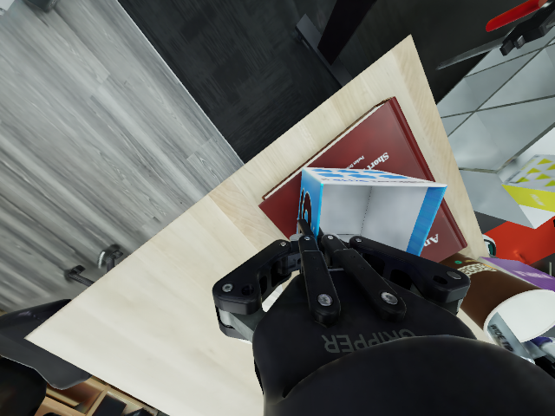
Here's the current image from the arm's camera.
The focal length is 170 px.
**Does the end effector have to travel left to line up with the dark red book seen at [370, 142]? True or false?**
false

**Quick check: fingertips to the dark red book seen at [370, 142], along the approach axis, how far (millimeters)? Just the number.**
55

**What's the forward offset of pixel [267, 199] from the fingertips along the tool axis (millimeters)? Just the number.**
57

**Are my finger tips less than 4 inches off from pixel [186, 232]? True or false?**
false

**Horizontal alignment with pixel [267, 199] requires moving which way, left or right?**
left

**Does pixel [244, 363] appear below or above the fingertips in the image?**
below

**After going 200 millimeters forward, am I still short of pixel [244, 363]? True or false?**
false

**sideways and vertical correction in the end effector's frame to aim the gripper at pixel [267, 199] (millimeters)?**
40 left and 13 up

